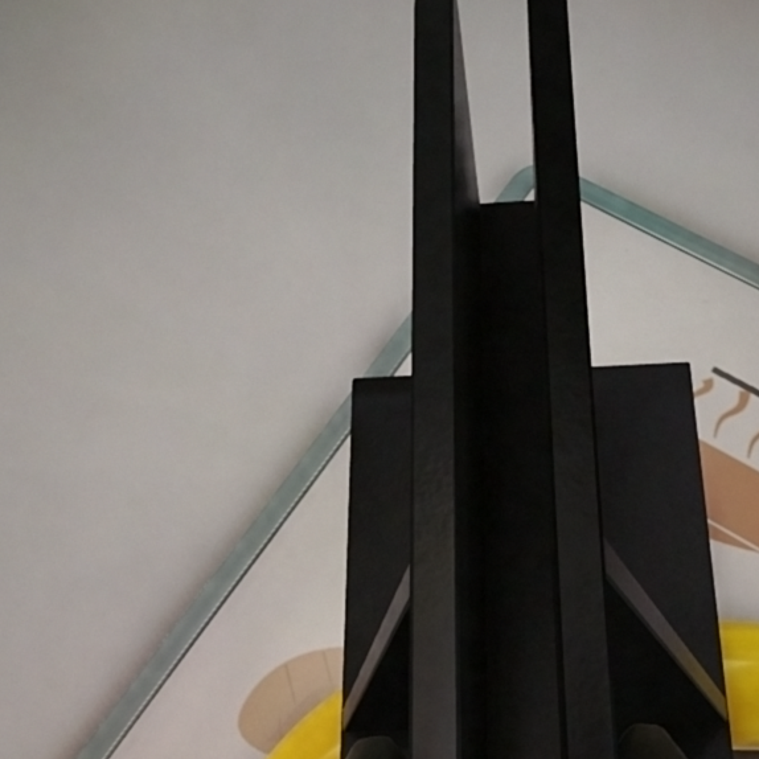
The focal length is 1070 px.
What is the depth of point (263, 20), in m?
0.416
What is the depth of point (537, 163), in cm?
12.6
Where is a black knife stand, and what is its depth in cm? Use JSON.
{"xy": [478, 495], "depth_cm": 14.5}
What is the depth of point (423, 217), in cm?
12.4
